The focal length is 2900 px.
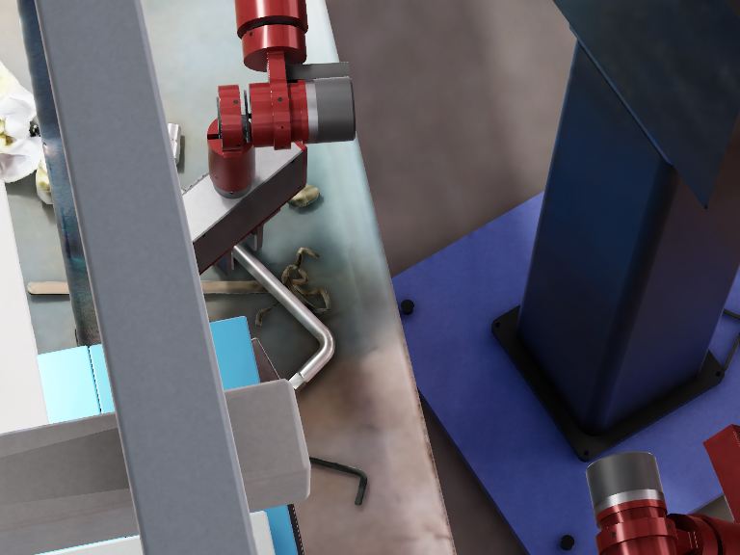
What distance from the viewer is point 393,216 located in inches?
136.45

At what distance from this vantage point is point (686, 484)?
3309 mm

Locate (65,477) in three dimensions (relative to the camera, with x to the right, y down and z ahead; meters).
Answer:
(-0.132, 0.087, 1.256)

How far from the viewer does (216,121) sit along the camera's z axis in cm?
259.8

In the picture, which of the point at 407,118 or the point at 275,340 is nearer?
the point at 275,340

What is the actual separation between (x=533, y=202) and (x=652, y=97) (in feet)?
2.919

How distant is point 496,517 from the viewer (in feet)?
10.907

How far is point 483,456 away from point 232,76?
0.633m

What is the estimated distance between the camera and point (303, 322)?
2.794 meters

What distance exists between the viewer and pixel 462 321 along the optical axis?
3.377 meters

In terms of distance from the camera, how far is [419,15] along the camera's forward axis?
11.715 ft

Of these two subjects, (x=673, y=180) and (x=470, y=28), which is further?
(x=470, y=28)

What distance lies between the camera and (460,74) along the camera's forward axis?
354.1cm

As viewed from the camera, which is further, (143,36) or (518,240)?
(518,240)

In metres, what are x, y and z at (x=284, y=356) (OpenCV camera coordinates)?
(-0.082, 0.077, 2.795)

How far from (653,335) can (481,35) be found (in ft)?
2.049

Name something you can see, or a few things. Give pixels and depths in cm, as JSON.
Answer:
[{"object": "black hex key", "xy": [317, 460], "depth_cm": 274.9}, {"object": "flat wooden stick", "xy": [222, 287], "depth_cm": 281.3}, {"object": "tangled strip", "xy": [291, 282], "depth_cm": 281.6}]

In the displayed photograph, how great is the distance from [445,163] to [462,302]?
7.83 inches
